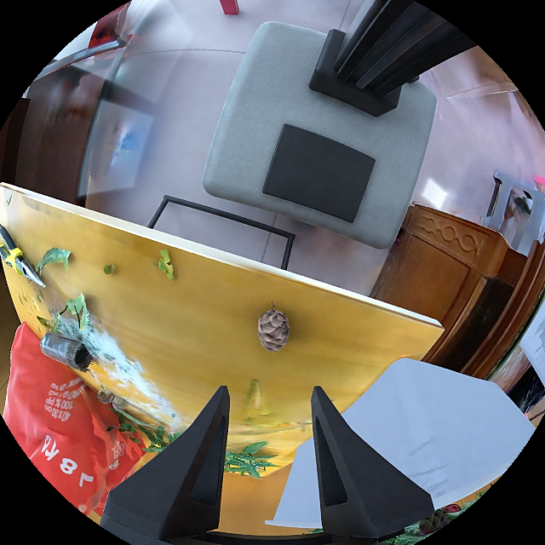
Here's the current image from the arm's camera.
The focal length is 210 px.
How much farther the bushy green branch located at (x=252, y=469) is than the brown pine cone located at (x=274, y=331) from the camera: 0.11 metres.
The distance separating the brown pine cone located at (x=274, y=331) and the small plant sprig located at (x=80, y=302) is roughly 0.18 metres.
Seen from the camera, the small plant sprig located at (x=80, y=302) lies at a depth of 0.14 metres.
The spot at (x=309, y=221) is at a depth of 0.44 metres.
